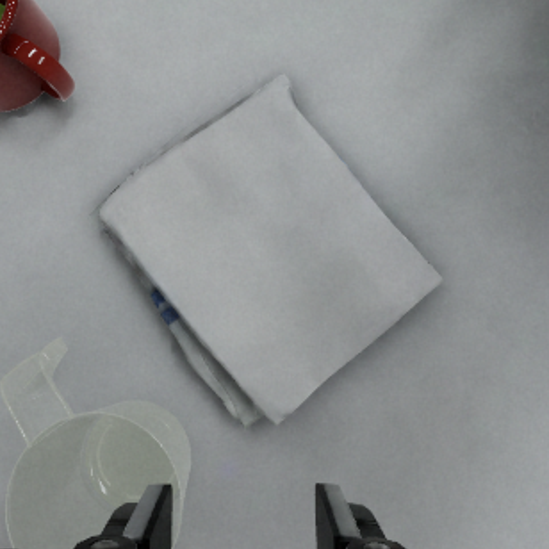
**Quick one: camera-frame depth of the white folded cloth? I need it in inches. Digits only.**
12.9

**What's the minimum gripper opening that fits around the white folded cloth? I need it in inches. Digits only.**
5.7

